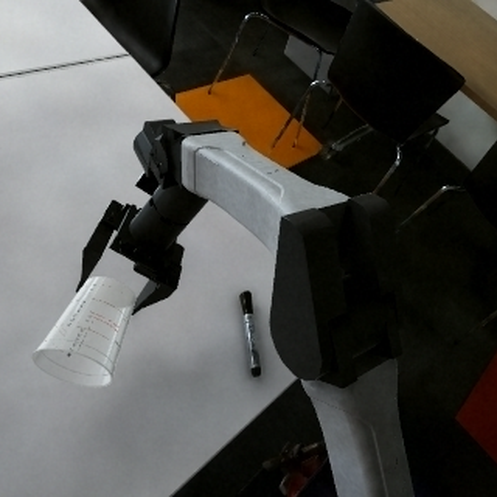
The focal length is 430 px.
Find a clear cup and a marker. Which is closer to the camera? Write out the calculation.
Clear cup: at (76, 331), depth ≈ 48.6 cm
Marker: at (250, 322), depth ≈ 68.0 cm
Depths: 48.6 < 68.0
Closer: clear cup
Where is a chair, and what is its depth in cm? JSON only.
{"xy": [412, 78], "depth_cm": 143.0}
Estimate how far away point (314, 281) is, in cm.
28.8
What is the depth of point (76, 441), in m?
0.53
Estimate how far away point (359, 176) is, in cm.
220.7
